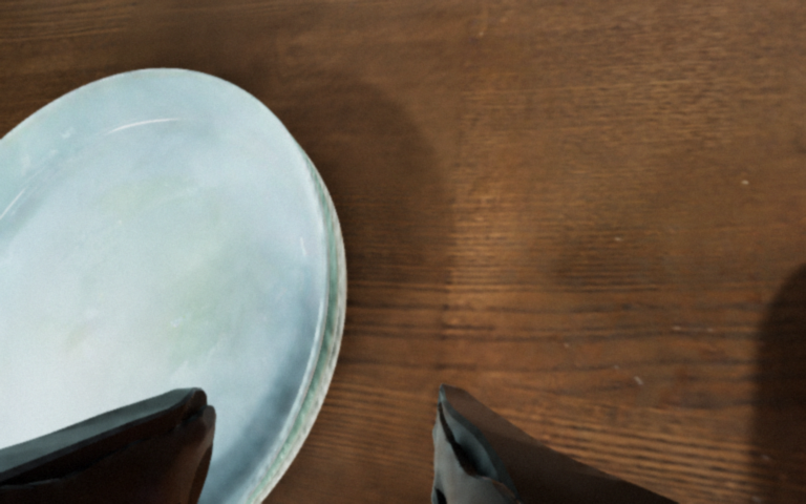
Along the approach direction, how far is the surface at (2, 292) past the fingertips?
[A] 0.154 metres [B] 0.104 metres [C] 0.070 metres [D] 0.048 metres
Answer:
[B]
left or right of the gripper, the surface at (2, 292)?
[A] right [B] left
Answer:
[B]
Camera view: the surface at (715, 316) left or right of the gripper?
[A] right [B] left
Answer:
[A]
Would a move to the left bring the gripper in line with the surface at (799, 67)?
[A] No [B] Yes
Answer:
[A]
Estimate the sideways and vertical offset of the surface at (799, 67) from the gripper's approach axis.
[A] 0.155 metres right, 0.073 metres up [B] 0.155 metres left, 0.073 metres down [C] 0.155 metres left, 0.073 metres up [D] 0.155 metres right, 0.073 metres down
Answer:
[A]
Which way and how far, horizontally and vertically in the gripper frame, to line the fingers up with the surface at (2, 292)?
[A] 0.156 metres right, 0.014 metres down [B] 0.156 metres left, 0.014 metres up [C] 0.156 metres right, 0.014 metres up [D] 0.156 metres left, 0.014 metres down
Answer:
[D]
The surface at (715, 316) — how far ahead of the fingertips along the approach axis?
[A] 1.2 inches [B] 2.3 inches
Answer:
[B]
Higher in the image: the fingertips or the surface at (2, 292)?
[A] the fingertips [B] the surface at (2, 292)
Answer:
[B]
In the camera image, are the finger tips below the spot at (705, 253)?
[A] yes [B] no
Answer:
[A]
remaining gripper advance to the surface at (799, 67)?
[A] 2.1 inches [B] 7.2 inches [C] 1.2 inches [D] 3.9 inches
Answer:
[D]
